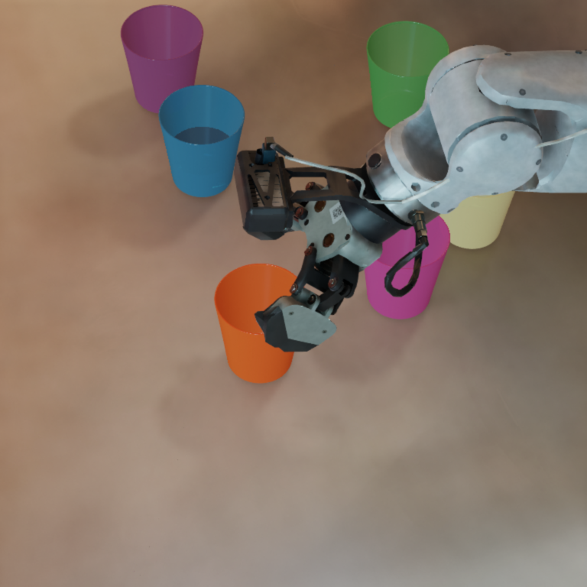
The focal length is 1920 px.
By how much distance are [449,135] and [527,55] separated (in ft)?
0.287

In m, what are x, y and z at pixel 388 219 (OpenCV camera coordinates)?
(0.075, -0.059, 1.527)

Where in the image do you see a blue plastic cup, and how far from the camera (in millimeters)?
(212,126), 1819 millimeters

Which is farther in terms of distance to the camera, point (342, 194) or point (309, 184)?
point (309, 184)

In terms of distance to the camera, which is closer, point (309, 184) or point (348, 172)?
point (348, 172)

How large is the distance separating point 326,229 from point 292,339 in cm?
9.5

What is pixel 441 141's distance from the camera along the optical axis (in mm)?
1496

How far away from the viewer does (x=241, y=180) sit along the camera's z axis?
4.901 ft

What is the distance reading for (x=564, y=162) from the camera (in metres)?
1.506

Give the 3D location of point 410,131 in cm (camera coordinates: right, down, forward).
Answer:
(9.3, -12.9, 153.4)

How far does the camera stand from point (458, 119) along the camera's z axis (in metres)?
1.470

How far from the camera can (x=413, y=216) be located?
1.514 m

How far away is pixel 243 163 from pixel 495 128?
0.653 feet

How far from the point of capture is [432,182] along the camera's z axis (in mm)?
1492

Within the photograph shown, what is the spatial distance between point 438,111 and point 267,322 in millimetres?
219

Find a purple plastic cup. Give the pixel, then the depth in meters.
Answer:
[159, 28], 1.876 meters

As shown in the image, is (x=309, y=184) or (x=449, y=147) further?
(x=309, y=184)

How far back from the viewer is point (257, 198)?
1.481 meters

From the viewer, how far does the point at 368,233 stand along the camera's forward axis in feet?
5.055
